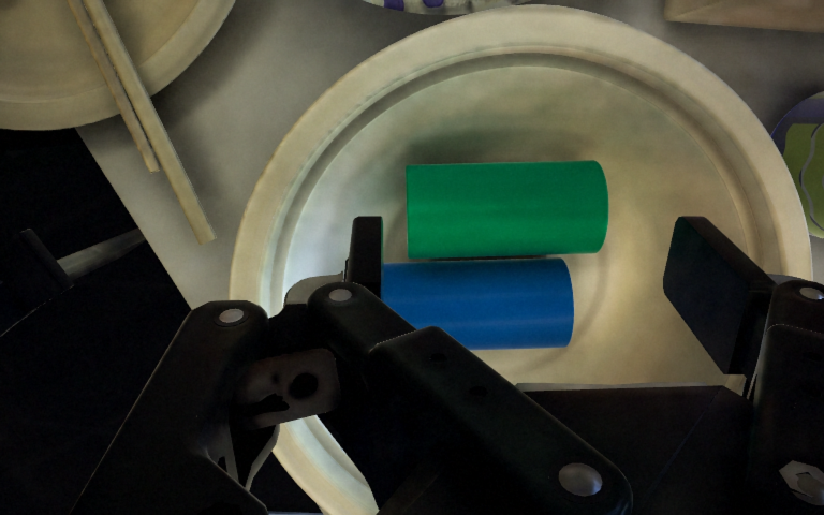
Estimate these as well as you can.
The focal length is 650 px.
Test item: indicate whether the chopstick at (180, 188) is located left or right of the gripper. Reply in plain English.
Answer: Left!
tcp to the chopsticks at (122, 107) along the approach axis, how far
Report lengths in centimetres. Reply in plain English.
Answer: Roughly 4 centimeters.
In which lateral direction, left or right, does the chopsticks at (122, 107) sit relative to the gripper? Reply in plain English.
Answer: Left for the chopsticks at (122, 107).
How far ahead of the fingertips, along the approach axis, is the green block at (462, 197) in centimetres? Reply in plain English.
Answer: Close to 2 centimeters.
For a straight-on approach to the spot at (788, 156), what lateral and vertical repositioning does the gripper need first in centimetres? Reply in plain English.
Answer: Roughly 9 centimeters to the right and 1 centimeter up.
What move in the gripper's own frame would carry the fingertips to the spot at (589, 71) in centimetres? Reply in plain English.
Answer: The spot at (589, 71) is 2 centimeters to the right, 4 centimeters up and 2 centimeters forward.
which direction should the robot hand go, and how much, to face the spot at (218, 106) straight on
Report lengths in centimetres. Reply in plain English.
Answer: Approximately 9 centimeters to the left and 2 centimeters up.
After going 2.3 centimeters forward, am I still short of the chopstick at (180, 188)? Reply YES or NO.
Answer: YES
